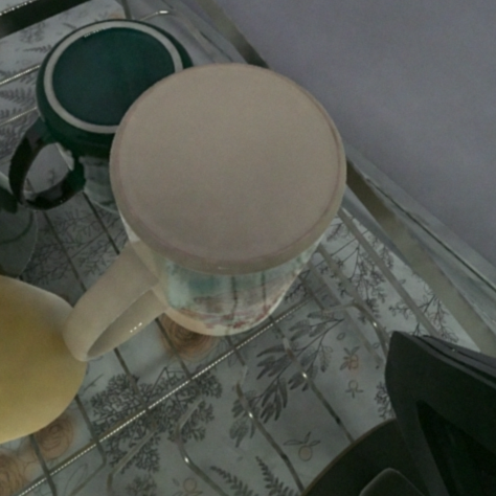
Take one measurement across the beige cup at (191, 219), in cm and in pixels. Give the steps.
Actual span ≈ 6.1 cm
Edge pixels: (115, 199), (312, 252)
Span in the image = √((312 - 115)² + (252 - 199)²) = 204 px
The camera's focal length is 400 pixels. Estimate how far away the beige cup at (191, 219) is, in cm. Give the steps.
Depth = focal length · actual span / span in the image = 400 · 6.1 / 204 = 12.0 cm
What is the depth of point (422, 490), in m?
0.143
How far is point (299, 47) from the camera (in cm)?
32.9
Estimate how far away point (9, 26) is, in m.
0.217
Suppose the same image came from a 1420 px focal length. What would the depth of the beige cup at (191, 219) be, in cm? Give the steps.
Depth = focal length · actual span / span in the image = 1420 · 6.1 / 204 = 42.5 cm
